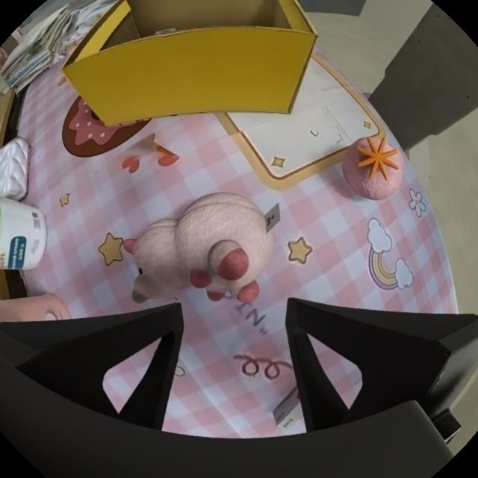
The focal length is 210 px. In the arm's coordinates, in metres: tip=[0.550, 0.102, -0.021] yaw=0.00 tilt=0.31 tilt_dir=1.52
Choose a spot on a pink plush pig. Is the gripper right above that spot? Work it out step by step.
Pink plush pig: at (228, 247)
Where the gripper would land: (234, 291)
Offset right in the image ≈ -0.003 m
Offset up in the image ≈ 0.032 m
Image right, in the arm's axes = (cos(yaw), sin(yaw)) = (cos(0.00), sin(0.00)) = (1.000, 0.000)
Image up, in the arm's axes = (-sin(yaw), cos(yaw)) = (0.000, 1.000)
Move = offset right · image right + offset up · image up = -0.003 · (1.000, 0.000) + 0.032 · (0.000, 1.000) = (-0.003, 0.032) m
Target = tip + move = (0.550, 0.102) + (-0.003, 0.032) = (0.547, 0.134) m
Length of the move = √((-0.003)² + 0.032²) = 0.032 m
Lined up (within 0.02 m)? 0.032 ≥ 0.02, so no
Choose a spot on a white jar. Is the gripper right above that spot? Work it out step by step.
White jar: at (32, 237)
Where the gripper would land: (234, 291)
Offset right in the image ≈ -0.247 m
Offset up in the image ≈ 0.043 m
Image right, in the arm's axes = (cos(yaw), sin(yaw)) = (cos(0.00), sin(0.00)) = (1.000, 0.000)
Image up, in the arm's axes = (-sin(yaw), cos(yaw)) = (0.000, 1.000)
Move = offset right · image right + offset up · image up = -0.247 · (1.000, 0.000) + 0.043 · (0.000, 1.000) = (-0.247, 0.043) m
Target = tip + move = (0.550, 0.102) + (-0.247, 0.043) = (0.303, 0.145) m
Length of the move = √((-0.247)² + 0.043²) = 0.251 m
Lined up (within 0.02 m)? 0.251 ≥ 0.02, so no
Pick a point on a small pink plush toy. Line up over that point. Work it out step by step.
Small pink plush toy: at (376, 166)
Where the gripper would land: (234, 291)
Offset right in the image ≈ 0.118 m
Offset up in the image ≈ 0.100 m
Image right, in the arm's axes = (cos(yaw), sin(yaw)) = (cos(0.00), sin(0.00)) = (1.000, 0.000)
Image up, in the arm's axes = (-sin(yaw), cos(yaw)) = (0.000, 1.000)
Move = offset right · image right + offset up · image up = 0.118 · (1.000, 0.000) + 0.100 · (0.000, 1.000) = (0.118, 0.100) m
Target = tip + move = (0.550, 0.102) + (0.118, 0.100) = (0.668, 0.202) m
Length of the move = √(0.118² + 0.100²) = 0.155 m
Lined up already (within 0.02 m)? 0.155 ≥ 0.02, so no
